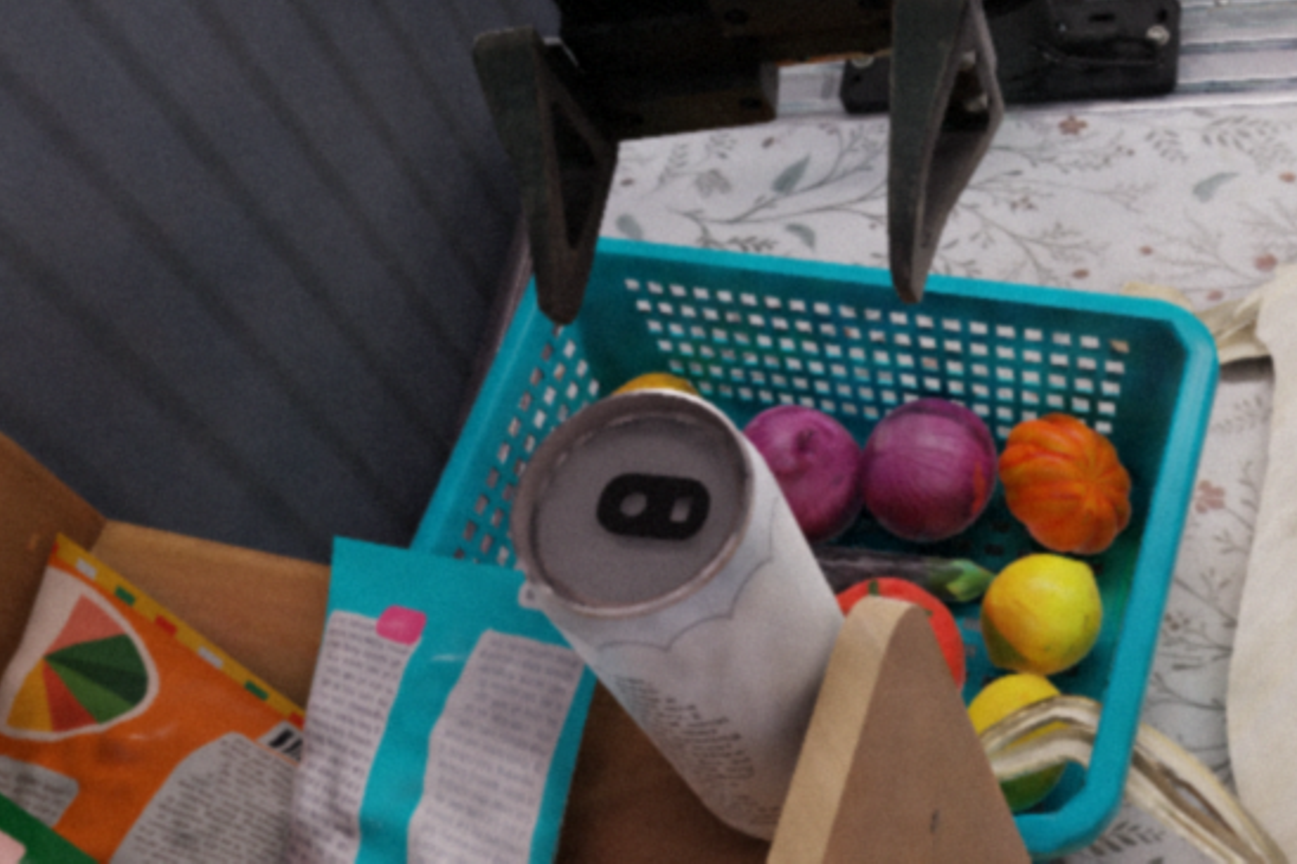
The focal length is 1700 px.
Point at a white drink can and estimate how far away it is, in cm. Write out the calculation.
Position in the image: (630, 493)
Edges: (604, 683), (795, 523)
Apparent size = √((795 − 604)² + (683 − 523)²) = 249 px
True size ≈ 5.5 cm
Distance = focal length × true size ÷ apparent size = 1700 × 5.5 ÷ 249 = 37.6 cm
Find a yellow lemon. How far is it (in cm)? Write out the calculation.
Position in the image: (1044, 590)
Edges: (980, 614), (1102, 614)
Apparent size = 1102 − 980 = 122 px
True size ≈ 5.5 cm
Distance = focal length × true size ÷ apparent size = 1700 × 5.5 ÷ 122 = 76.6 cm
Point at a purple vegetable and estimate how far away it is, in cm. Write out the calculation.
Position in the image: (917, 458)
Edges: (930, 398), (930, 539)
Apparent size = 539 − 398 = 141 px
True size ≈ 7.1 cm
Distance = focal length × true size ÷ apparent size = 1700 × 7.1 ÷ 141 = 85.6 cm
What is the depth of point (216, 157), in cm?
81.7
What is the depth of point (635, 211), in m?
1.045
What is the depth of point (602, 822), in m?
0.479
